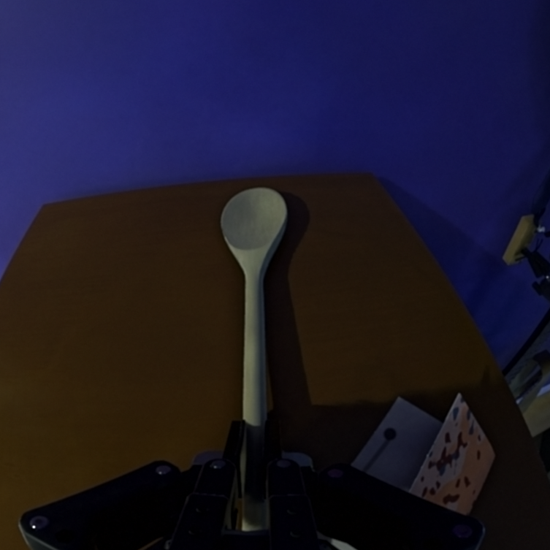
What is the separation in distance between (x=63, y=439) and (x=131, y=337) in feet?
0.25

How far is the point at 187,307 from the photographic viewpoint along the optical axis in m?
0.21

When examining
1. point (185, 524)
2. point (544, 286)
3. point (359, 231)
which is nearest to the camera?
point (185, 524)

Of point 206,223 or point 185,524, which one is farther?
point 206,223

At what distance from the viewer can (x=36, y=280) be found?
0.740 feet

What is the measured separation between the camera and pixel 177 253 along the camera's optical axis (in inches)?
9.86

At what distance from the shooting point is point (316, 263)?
0.806 ft

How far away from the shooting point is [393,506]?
78 mm

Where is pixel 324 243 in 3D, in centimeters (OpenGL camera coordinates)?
(3.9, 2.4, -26.2)

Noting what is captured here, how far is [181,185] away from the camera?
1.058ft

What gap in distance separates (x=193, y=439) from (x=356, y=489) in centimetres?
9.3

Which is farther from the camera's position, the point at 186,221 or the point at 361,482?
the point at 186,221

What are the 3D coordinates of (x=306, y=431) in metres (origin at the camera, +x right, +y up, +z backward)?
(0.016, -0.079, -0.158)

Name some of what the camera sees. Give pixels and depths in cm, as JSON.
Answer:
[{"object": "light wooden spoon", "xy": [248, 223], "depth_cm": 27.2}]

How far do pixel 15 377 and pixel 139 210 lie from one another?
0.601 ft

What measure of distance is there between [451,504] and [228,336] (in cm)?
15.4

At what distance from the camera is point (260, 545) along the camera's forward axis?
0.07 m

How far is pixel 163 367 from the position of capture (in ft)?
0.60
